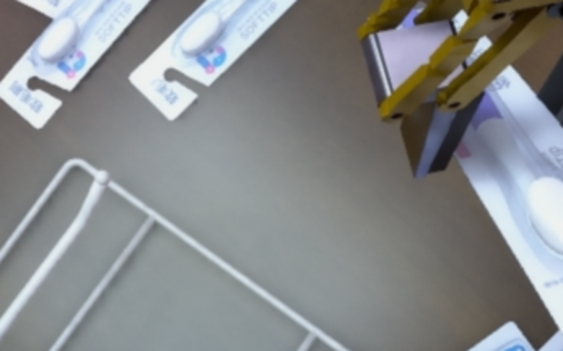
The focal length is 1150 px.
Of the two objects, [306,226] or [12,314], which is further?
[306,226]

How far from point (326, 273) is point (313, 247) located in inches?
0.68

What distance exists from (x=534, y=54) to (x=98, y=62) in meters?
0.265

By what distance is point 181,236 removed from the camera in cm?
68.2

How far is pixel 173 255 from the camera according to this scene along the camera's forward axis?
2.246ft

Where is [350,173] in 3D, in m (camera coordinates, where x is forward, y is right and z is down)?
(0.682, 0.041, -0.001)

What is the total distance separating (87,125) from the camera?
0.711 m

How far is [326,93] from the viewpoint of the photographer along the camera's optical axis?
69.6cm

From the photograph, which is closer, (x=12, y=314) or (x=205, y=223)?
(x=12, y=314)

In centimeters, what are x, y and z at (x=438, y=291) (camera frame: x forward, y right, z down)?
(65.9, 9.0, 6.7)

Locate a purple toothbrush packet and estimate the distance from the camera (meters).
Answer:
(549, 192), 0.364 meters

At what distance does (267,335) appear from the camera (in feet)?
2.185

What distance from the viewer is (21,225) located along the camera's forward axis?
2.284 ft

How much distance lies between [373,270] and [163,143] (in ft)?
0.491

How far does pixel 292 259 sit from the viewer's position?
2.214 ft

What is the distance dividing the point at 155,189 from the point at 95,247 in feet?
0.166

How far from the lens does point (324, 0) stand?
710mm

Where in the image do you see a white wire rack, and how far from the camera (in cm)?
[36, 281], 39.3 cm
